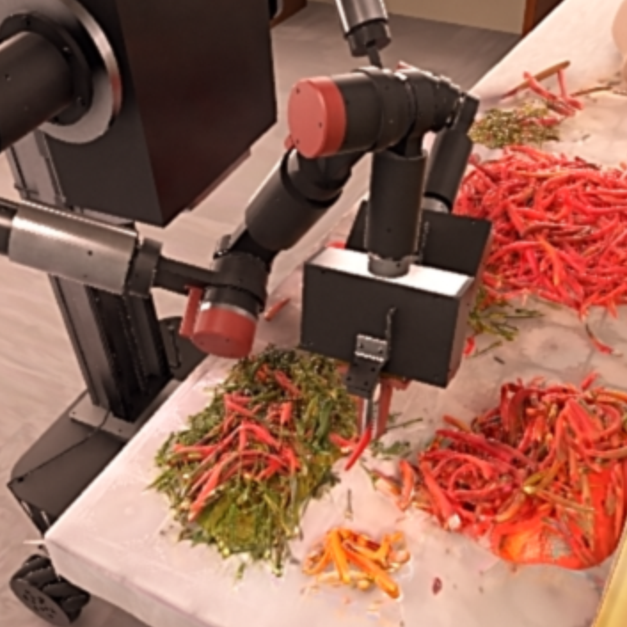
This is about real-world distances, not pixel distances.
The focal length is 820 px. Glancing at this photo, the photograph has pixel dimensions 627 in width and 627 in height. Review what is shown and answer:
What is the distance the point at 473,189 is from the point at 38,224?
0.692 m

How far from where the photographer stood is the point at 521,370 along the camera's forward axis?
0.984m

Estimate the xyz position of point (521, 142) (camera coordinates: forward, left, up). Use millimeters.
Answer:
(1384, -336, 273)

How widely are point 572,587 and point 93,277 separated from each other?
54.6 cm

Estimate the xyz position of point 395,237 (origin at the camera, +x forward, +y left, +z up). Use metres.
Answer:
(0.669, -0.065, 0.060)

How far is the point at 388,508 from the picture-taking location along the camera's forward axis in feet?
2.738

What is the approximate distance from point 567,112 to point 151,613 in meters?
1.092

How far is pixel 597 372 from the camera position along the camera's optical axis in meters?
0.975

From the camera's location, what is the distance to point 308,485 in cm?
85.6

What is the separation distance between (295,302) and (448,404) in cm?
26.9

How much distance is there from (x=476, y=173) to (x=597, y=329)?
13.96 inches

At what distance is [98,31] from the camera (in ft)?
2.737

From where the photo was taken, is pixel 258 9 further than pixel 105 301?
No

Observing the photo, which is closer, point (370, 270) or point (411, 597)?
point (370, 270)

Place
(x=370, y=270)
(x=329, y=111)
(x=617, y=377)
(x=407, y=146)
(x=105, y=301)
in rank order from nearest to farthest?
1. (x=329, y=111)
2. (x=407, y=146)
3. (x=370, y=270)
4. (x=617, y=377)
5. (x=105, y=301)

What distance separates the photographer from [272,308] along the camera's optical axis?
1.086 m

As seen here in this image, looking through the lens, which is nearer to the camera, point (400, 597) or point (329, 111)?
point (329, 111)

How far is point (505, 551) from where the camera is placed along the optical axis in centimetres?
78.1

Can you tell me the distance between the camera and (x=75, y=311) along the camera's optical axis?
139.8 cm

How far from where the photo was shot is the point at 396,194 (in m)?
0.653

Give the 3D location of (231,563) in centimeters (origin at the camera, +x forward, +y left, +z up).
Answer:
(79.0, 8.1, -25.0)

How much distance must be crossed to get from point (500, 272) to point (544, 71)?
62.2cm

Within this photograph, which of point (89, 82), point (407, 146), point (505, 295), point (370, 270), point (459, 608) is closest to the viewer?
point (407, 146)
